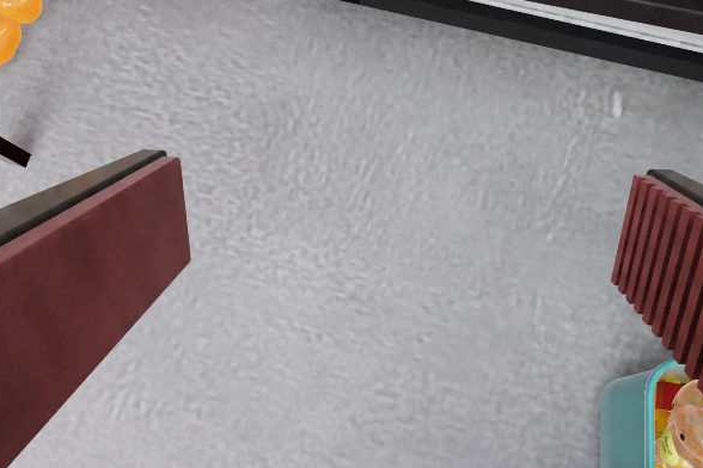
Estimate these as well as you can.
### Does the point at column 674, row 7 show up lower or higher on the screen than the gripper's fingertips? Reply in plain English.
In the image, the point at column 674, row 7 appears higher than the gripper's fingertips.

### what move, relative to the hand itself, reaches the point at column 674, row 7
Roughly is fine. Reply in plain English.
In the tool frame, the point at column 674, row 7 is offset from the fingertips by 5 in to the right, 2 in up and 7 in forward.

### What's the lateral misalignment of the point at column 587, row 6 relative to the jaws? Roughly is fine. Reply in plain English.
The TCP must translate sideways to align with the point at column 587, row 6, by 3 in to the right.

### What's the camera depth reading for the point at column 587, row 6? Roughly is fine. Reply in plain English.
Looking through the camera, the point at column 587, row 6 is about 11 in away.

